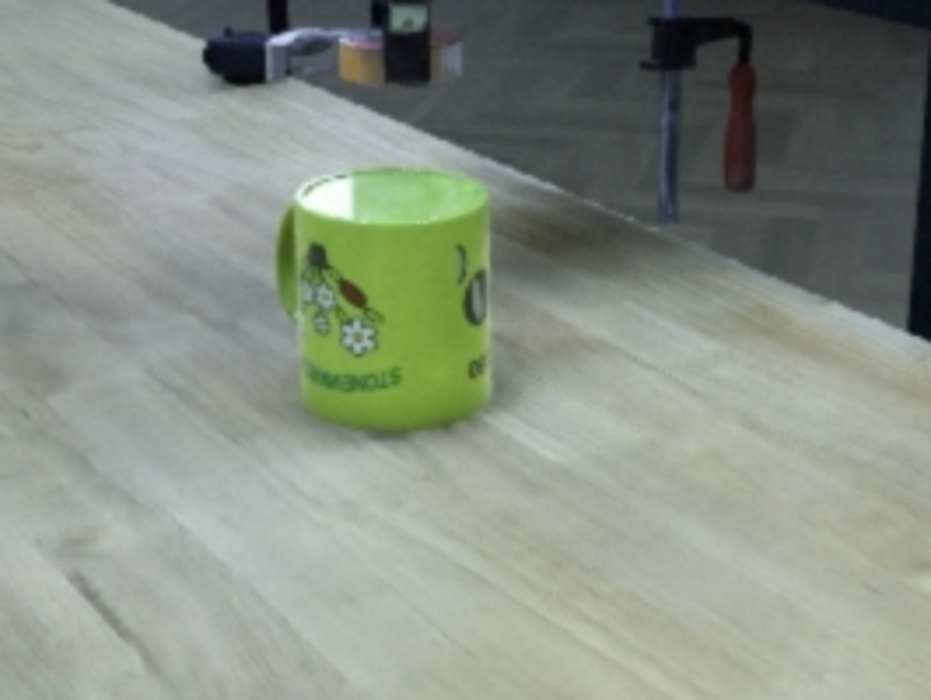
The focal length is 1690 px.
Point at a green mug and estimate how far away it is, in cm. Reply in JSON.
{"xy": [411, 253], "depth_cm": 70.3}
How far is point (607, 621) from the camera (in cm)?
59.6
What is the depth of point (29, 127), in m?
1.188
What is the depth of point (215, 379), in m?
0.785
